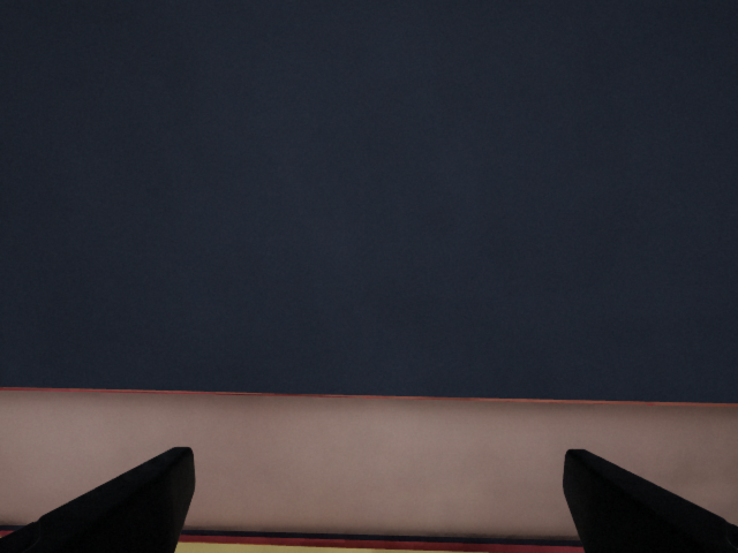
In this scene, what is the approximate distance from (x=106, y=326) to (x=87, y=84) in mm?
79

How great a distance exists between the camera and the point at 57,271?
17.0 cm

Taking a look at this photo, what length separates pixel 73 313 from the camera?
6.74 inches

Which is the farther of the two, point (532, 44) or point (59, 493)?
point (59, 493)

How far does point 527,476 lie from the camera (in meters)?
0.17

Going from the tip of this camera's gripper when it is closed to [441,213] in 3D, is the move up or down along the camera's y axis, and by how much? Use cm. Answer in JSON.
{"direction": "up", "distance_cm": 6.3}

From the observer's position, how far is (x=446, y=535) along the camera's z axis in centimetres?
17.8

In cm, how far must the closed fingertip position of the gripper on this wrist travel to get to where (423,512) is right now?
7.7

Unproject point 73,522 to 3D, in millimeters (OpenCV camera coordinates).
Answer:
(-44, 37, 77)

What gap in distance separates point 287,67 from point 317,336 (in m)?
0.09

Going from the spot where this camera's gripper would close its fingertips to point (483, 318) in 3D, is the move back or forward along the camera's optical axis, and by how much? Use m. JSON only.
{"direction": "forward", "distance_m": 0.052}

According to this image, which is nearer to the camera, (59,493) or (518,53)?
(518,53)

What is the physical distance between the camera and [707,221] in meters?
0.16

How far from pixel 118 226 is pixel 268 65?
0.07m

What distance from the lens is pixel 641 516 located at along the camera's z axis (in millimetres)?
83

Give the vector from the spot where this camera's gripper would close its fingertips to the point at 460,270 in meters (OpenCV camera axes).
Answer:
(0.027, -0.045, 0.051)

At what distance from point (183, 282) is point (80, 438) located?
0.07m

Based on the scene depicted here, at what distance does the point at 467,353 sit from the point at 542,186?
0.189ft

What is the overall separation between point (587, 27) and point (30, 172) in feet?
0.60

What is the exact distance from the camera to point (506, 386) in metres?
0.17

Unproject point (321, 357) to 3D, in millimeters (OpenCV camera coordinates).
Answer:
(-16, 27, 168)

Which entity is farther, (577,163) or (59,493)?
(59,493)

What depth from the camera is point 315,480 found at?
0.586 feet

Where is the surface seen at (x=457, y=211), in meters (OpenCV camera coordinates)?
(0.028, -0.021, 0.162)

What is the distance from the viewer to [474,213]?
0.16m
